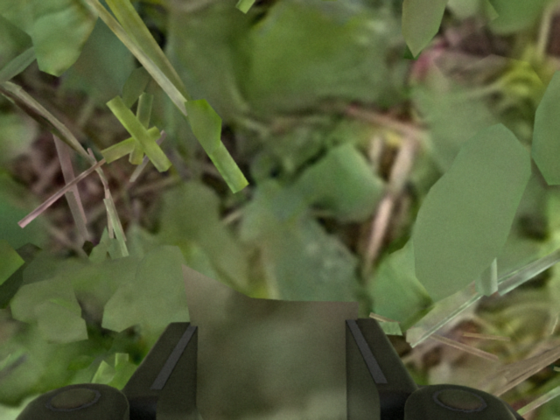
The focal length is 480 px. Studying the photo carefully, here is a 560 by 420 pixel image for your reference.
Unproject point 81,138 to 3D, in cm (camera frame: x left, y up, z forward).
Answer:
(11.0, 4.0, 26.5)

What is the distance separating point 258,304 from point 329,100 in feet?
0.541

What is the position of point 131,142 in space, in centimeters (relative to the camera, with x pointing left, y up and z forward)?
(7.3, 3.3, 23.3)

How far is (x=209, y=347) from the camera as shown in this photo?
92mm

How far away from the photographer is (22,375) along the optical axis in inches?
9.89

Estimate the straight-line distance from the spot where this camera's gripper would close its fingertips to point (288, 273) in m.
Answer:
0.154

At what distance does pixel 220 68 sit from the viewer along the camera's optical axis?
0.824 ft

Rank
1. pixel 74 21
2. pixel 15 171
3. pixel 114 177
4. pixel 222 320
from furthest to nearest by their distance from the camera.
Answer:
pixel 114 177 → pixel 15 171 → pixel 74 21 → pixel 222 320

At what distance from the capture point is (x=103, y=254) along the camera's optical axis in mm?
242

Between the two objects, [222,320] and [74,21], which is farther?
[74,21]

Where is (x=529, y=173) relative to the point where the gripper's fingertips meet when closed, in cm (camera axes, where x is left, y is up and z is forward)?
(-8.6, 4.5, 6.2)

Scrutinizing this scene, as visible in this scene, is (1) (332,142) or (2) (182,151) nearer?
(1) (332,142)

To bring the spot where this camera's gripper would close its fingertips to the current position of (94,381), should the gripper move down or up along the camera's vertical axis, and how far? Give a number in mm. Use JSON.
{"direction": "down", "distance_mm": 41}

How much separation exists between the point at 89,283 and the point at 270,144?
0.413 ft

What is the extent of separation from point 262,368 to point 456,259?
104mm

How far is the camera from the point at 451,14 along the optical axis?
0.238 metres

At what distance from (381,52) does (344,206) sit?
0.078 metres

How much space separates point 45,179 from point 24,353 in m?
0.093

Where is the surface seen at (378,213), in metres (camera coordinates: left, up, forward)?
(-0.050, -0.002, 0.242)

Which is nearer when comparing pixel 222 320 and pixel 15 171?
pixel 222 320

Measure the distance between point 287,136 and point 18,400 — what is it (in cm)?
19.6

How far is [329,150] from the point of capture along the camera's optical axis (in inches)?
9.49

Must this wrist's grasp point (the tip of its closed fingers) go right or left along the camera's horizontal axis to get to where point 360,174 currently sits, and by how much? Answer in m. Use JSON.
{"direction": "right", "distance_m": 0.042}

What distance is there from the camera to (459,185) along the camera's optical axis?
172mm

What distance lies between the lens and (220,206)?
265 millimetres

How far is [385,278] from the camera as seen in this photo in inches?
9.54

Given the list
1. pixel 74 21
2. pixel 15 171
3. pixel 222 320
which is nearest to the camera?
pixel 222 320
